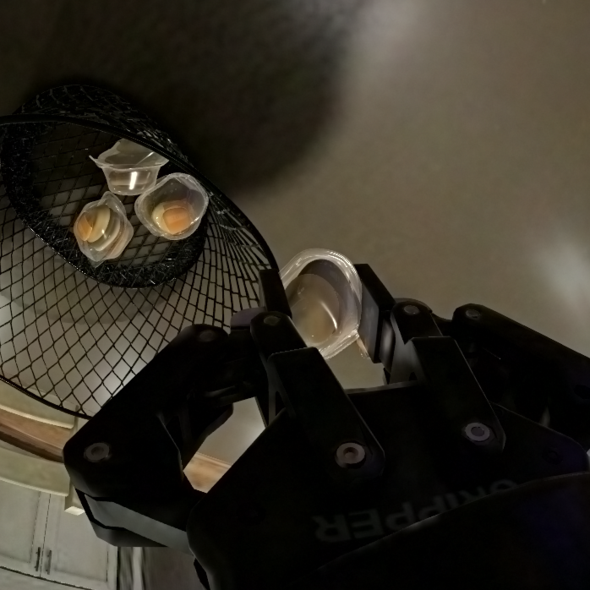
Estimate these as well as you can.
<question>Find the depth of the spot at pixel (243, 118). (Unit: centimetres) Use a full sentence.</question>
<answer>In this image, the depth of the spot at pixel (243, 118) is roughly 24.6 centimetres.</answer>
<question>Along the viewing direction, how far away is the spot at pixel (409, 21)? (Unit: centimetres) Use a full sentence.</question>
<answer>Along the camera's viewing axis, the spot at pixel (409, 21) is 22.1 centimetres out.</answer>
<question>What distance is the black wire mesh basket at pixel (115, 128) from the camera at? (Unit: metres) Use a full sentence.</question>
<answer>The range from the camera to the black wire mesh basket at pixel (115, 128) is 0.135 metres.</answer>
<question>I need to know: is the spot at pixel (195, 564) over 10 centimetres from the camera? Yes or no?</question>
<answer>No.</answer>
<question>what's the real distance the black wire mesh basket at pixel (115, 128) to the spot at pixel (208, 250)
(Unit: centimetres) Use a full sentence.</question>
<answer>The distance of the black wire mesh basket at pixel (115, 128) from the spot at pixel (208, 250) is about 17.1 centimetres.</answer>
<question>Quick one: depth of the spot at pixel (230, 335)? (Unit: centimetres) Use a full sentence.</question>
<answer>The distance between the lens and the spot at pixel (230, 335) is 12.9 centimetres.</answer>
